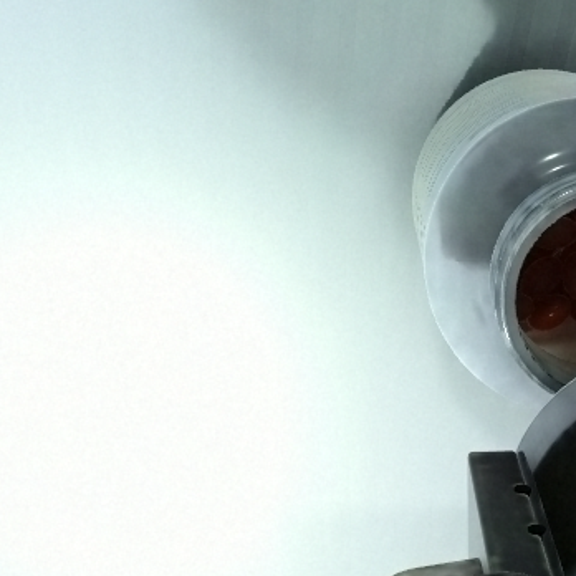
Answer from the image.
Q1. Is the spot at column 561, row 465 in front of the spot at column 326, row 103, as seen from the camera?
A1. Yes.

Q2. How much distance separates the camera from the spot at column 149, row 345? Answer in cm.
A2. Somewhere near 29.8cm.

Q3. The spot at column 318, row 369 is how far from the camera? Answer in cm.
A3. About 29.7cm.

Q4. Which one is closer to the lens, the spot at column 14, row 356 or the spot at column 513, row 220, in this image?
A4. The nearer one is the spot at column 513, row 220.

